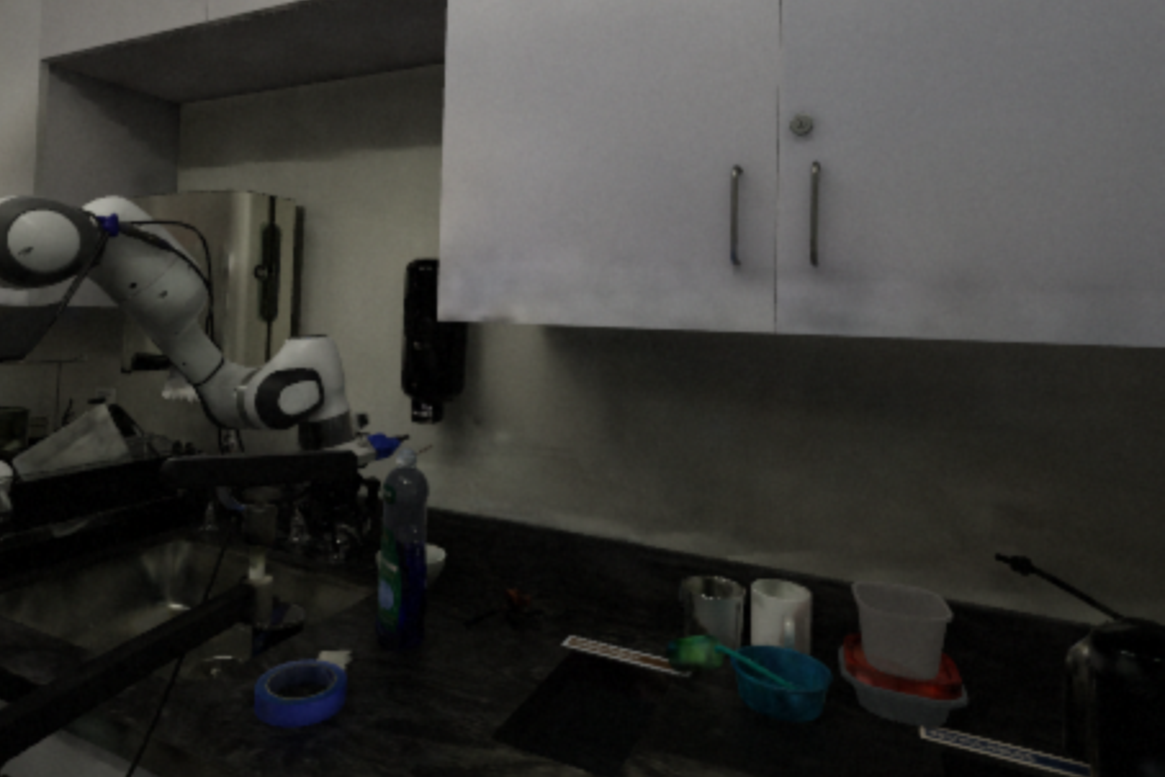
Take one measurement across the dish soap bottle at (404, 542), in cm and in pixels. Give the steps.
Physical size ≈ 27.4 cm
Endpoints: (398, 652), (410, 448)
Size in pixels = √((410 − 398)² + (652 − 448)²) = 204 px
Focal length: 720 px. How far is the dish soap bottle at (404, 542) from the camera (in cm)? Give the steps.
Distance from the camera = focal length × physical size / size in pixels = 720 × 27.4 / 204 = 96.7 cm
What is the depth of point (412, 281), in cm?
125.8
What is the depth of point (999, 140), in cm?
69.4
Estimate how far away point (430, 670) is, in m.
0.949
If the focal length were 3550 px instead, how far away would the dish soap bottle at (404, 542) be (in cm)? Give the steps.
Distance from the camera = focal length × physical size / size in pixels = 3550 × 27.4 / 204 = 476.8 cm
